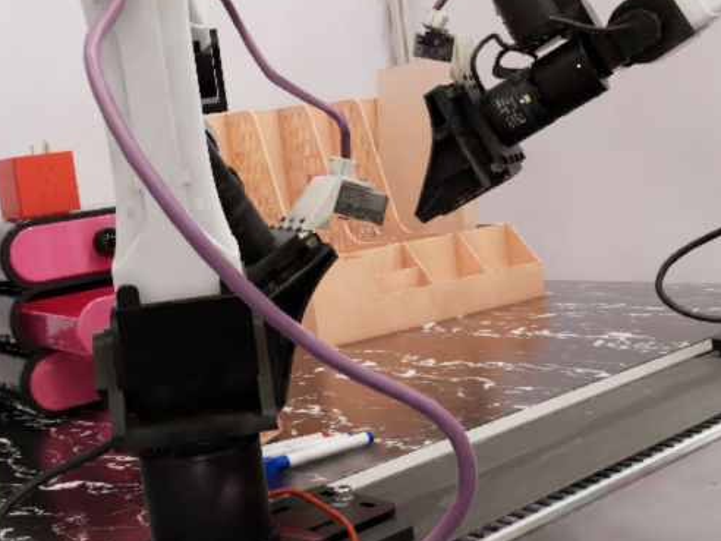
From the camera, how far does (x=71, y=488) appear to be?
0.787 m

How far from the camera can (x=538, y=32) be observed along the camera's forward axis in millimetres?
971

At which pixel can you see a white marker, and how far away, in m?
(312, 455), 0.775 m

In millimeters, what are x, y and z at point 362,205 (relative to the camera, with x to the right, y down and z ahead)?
(2, -46, 793)

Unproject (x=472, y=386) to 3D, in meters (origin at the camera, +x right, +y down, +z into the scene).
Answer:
(0.095, 0.098, 0.943)

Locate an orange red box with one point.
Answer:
[49, 195]

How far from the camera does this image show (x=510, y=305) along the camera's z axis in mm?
1317

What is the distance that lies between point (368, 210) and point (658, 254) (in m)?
0.775

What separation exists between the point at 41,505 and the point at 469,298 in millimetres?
653

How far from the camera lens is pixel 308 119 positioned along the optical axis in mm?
1444

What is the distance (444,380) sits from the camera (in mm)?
977

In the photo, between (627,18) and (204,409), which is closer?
(204,409)

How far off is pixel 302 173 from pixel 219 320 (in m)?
0.950

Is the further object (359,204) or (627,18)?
(627,18)

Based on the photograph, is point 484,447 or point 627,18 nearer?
point 484,447

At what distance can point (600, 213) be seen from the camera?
1524mm

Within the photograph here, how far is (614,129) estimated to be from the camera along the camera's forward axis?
58.34 inches

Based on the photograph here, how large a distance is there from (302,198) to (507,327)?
431mm

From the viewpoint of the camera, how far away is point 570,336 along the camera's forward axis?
43.18 inches
